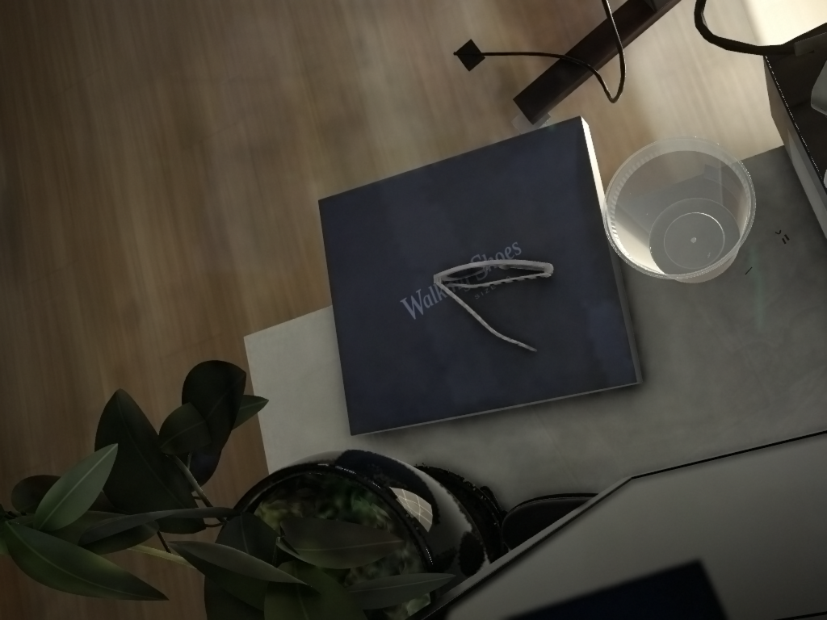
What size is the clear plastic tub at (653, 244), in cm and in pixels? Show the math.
Actual size ≈ 11.7 cm
Edges: (646, 274), (712, 141)
Size in pixels = √((712 − 646)² + (274 − 141)²) = 148 px
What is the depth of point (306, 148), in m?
1.715
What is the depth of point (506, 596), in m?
0.305
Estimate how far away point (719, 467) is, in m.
0.613
